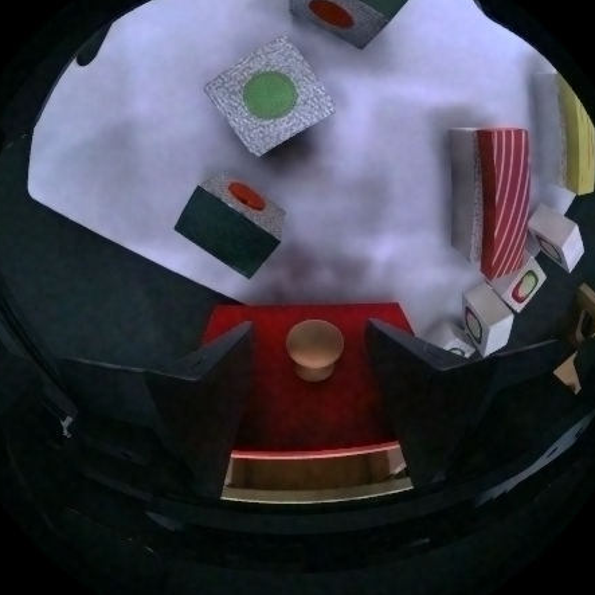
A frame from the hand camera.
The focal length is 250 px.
dist the white sushi slice located at [484, 309] to the spot at [374, 519] ... 15 centimeters
the rice located at [472, 250] distance from viewpoint ... 11 centimeters
the white sushi slice located at [484, 309] depth value ... 13 centimeters
direct distance the rice located at [472, 250]–the spot at [61, 337] ... 37 centimeters
the spot at [239, 96] camera range ... 7 centimeters
the red striped sushi topping located at [497, 195] observed depth ... 8 centimeters
